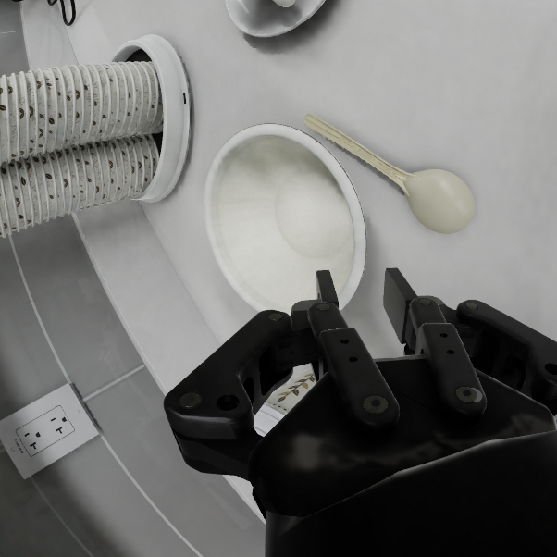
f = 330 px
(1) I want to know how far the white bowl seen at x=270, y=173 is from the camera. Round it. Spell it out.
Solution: Twenty-eight centimetres
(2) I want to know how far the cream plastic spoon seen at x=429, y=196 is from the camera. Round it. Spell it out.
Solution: Twenty centimetres
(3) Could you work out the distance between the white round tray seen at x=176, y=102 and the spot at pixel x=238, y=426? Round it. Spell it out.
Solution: Thirty-four centimetres
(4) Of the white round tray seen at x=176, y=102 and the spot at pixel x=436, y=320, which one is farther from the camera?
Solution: The white round tray seen at x=176, y=102
